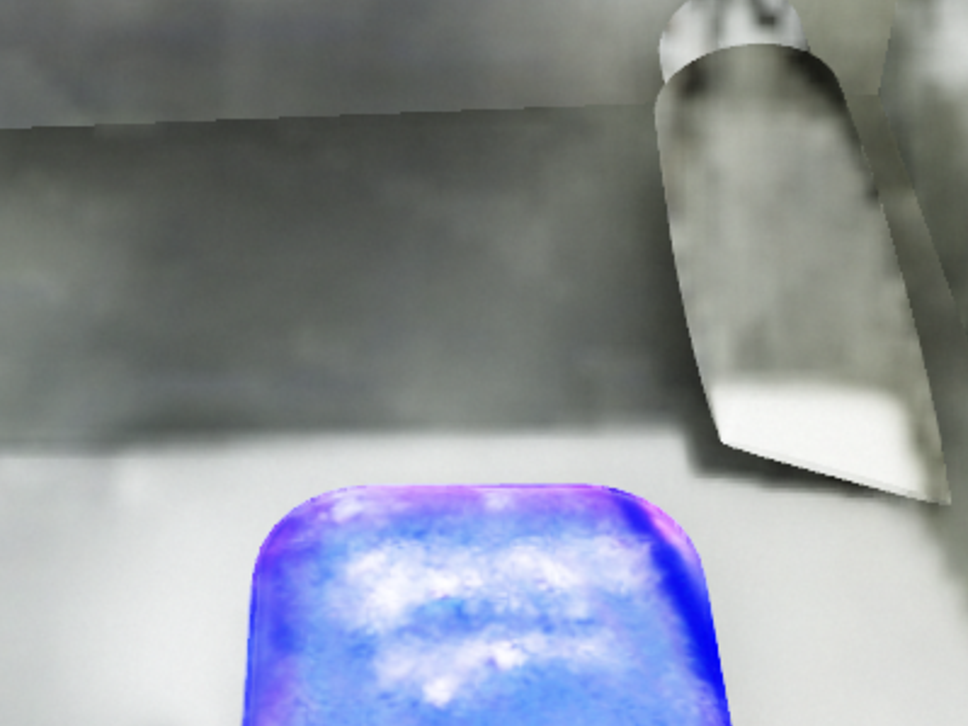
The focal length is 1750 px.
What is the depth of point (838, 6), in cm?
32.6
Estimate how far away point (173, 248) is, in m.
0.32
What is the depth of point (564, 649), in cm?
23.0
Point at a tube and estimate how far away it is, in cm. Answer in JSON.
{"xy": [772, 363], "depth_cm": 26.3}
